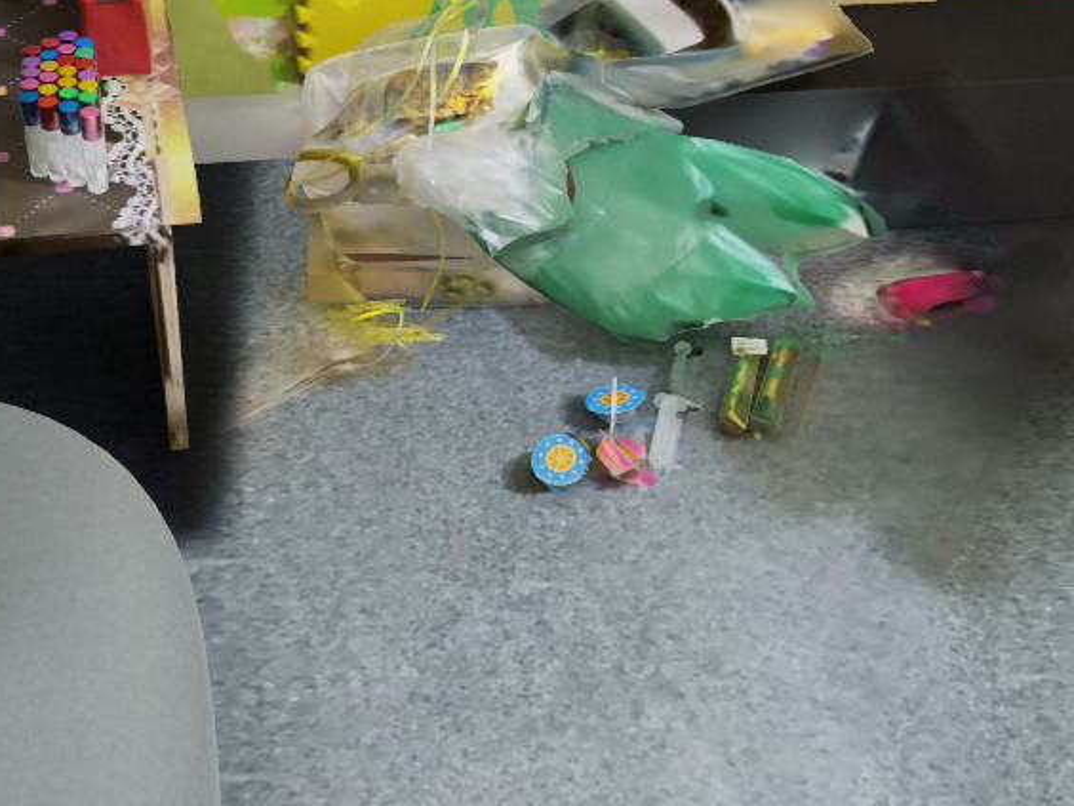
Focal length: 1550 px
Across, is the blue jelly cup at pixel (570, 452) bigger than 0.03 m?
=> yes
